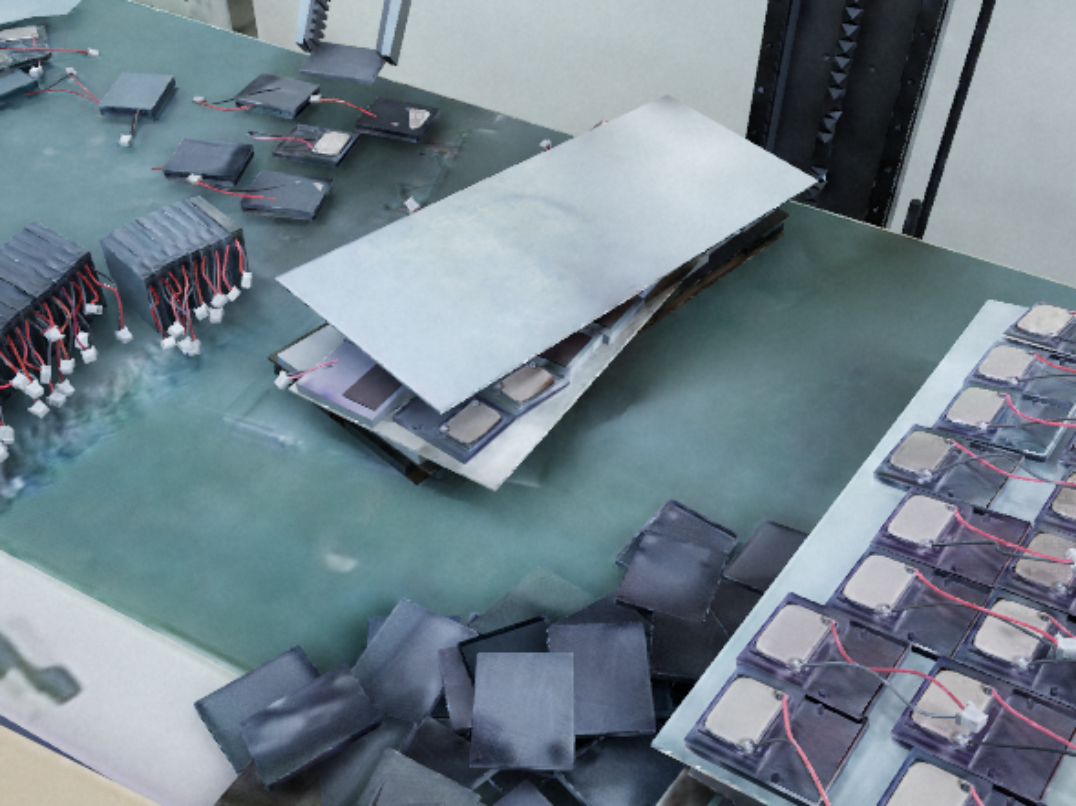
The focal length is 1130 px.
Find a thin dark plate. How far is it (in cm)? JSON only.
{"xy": [284, 741], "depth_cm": 28.2}
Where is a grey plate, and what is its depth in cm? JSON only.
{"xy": [556, 231], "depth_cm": 40.7}
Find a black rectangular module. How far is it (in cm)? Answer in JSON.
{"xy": [1033, 673], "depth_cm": 23.8}
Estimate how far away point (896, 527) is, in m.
0.277
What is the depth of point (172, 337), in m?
0.388
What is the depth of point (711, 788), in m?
0.243
